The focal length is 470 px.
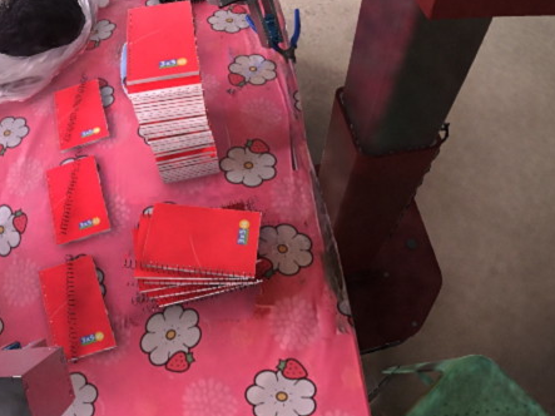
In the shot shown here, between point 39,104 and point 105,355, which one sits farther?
point 39,104

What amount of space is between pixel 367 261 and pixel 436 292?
21.6cm

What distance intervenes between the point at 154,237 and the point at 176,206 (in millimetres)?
47

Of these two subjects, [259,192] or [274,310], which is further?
[259,192]

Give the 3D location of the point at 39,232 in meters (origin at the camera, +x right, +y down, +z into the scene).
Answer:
(-0.332, 0.041, 0.595)

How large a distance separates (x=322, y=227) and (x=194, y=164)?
189 millimetres

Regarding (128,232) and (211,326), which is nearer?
(211,326)

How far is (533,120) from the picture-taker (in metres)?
1.792

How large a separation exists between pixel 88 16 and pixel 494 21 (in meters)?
2.084

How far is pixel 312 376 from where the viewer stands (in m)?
0.528

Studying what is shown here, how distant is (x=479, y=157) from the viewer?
5.556ft

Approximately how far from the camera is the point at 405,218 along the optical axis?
3.942 feet

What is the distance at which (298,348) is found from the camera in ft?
1.783

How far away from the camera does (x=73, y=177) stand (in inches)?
24.39

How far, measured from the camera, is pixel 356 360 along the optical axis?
1.767 ft

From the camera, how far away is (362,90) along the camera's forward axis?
59.8 centimetres

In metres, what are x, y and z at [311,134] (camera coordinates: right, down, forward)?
(0.126, -0.271, 1.712)

